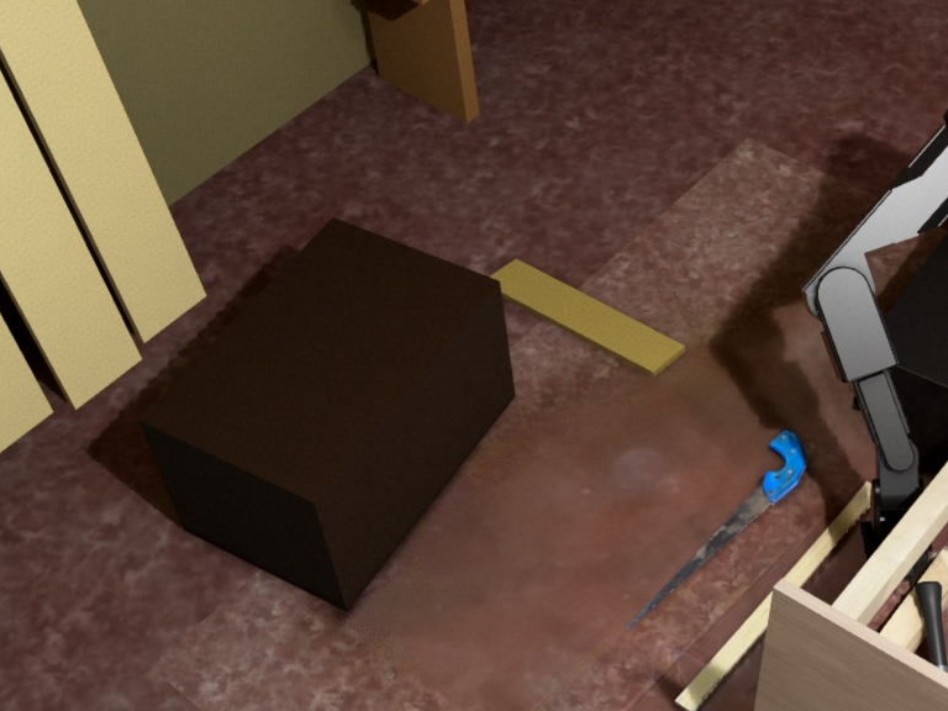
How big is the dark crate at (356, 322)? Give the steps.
Actual span ≈ 62.1 cm
Opposite edges: (217, 547), (442, 259)
Span in the image = √((442 - 217)² + (547 - 259)²) = 365 px
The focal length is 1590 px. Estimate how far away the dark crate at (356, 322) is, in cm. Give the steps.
Distance = focal length · actual span / span in the image = 1590 · 62.1 / 365 = 270.5 cm
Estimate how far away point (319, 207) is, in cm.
331.1
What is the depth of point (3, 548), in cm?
277.0
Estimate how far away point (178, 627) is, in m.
2.63
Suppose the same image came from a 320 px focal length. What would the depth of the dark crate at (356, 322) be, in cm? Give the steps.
Distance = focal length · actual span / span in the image = 320 · 62.1 / 365 = 54.4 cm
